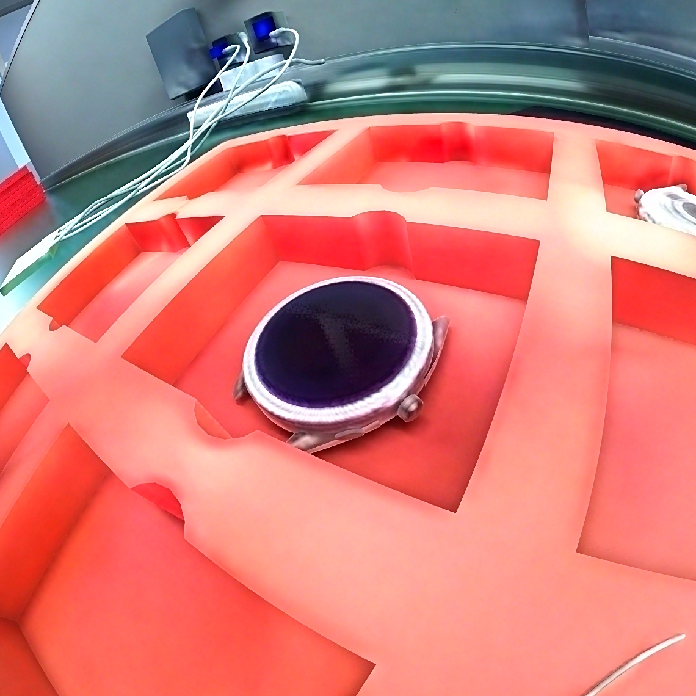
Input: Find the depth of the pale rectangular block @ <35, 262>.
Output: 286 millimeters
Input: More than 80 millimeters between the camera and the point at <255, 279>? (Y/N)
Output: Y
Input: depth from camera for the point at <23, 412>
Output: 107 millimeters
Input: Tell me the distance between the pale rectangular block @ <35, 262> and the point at <334, 456>.
Output: 404 millimeters
Input: From where this photo was taken, how far away is the point at <334, 456>?
Output: 70 millimeters
